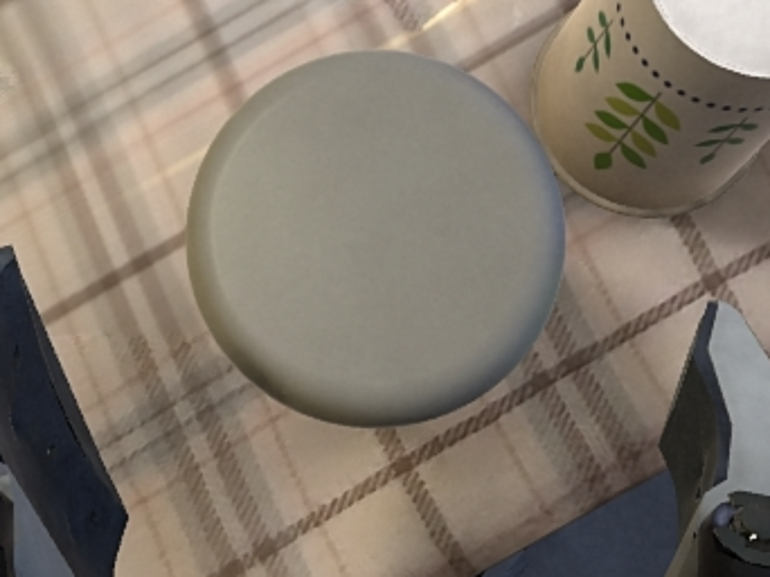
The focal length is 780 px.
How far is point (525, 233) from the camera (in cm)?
13.3
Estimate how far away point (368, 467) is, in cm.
23.1
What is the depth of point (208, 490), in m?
0.23
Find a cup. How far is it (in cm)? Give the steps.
Position in the image: (352, 190)
Endpoints: (185, 238), (564, 238)
Size in pixels = 564 - 185 = 379 px
Physical size ~ 6.6 cm
Depth = focal length * physical size / size in pixels = 780 * 6.6 / 379 = 13.6 cm
